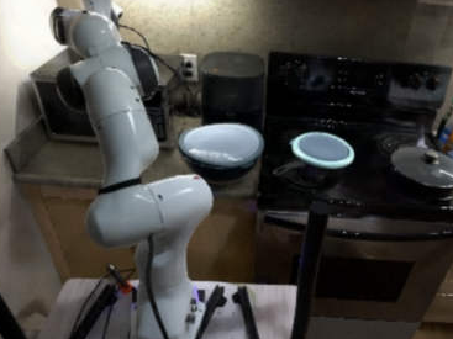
Let's figure out how wide the black air fryer at (245, 77) is. About 0.8 ft.
Please compute the straight-line distance between the large blue bowl at (225, 174) and the glass lid at (407, 164). About 2.1 ft.
